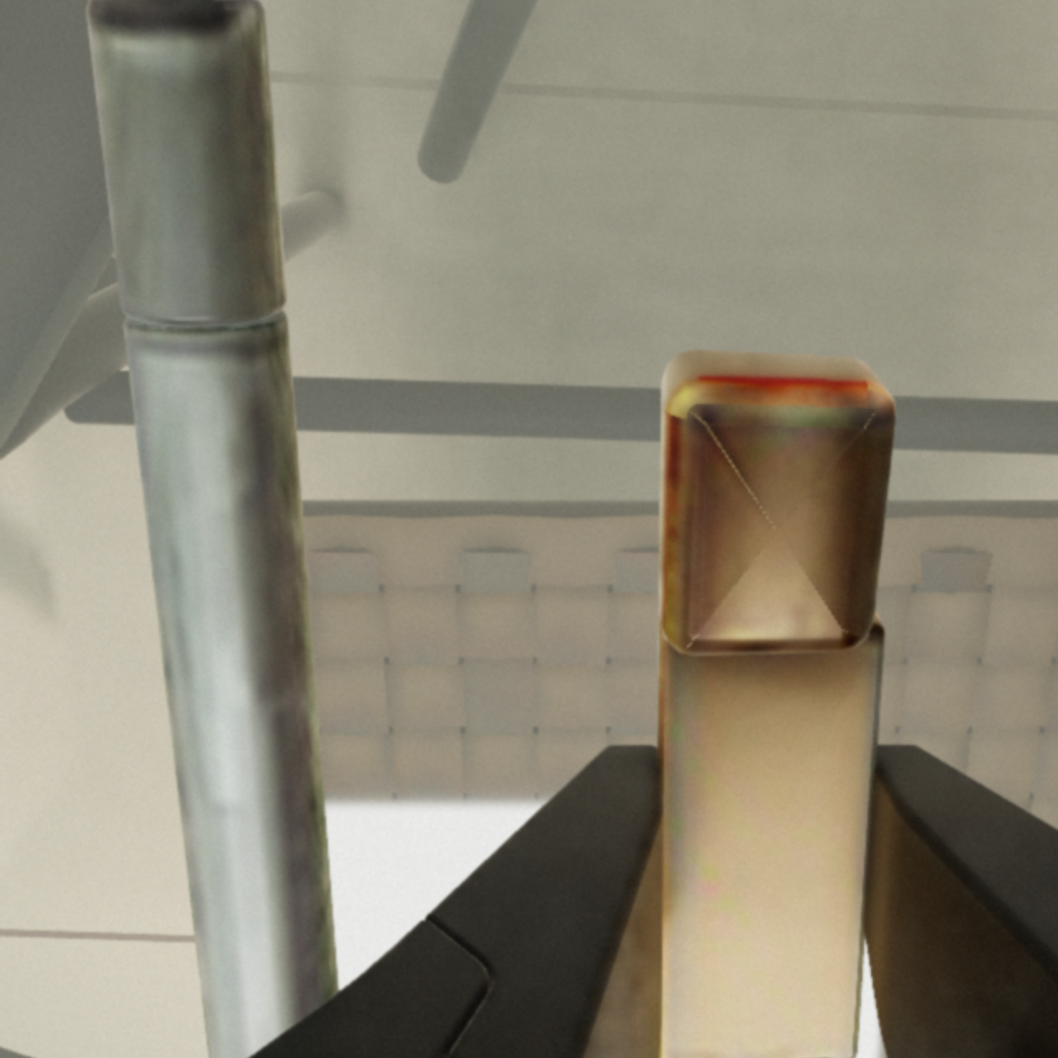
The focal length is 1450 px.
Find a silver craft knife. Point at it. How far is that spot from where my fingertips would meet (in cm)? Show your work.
Where the fingertips would meet: pixel (739, 810), depth ≈ 11.2 cm
Silver craft knife: pixel (182, 126), depth ≈ 10.4 cm
Forward = object depth - fingertip depth = 10.4 - 11.2 = -0.8 cm
Right of the fingertips ≈ -4.1 cm
Down from the fingertips ≈ -5.1 cm
Total distance = sqrt(forward^2 + right^2 + down^2) = sqrt((-0.8)^2 + (-4.1)^2 + (-5.1)^2) = 6.6 cm
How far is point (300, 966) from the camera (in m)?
0.132
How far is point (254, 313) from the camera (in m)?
0.112
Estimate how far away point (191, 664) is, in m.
0.120
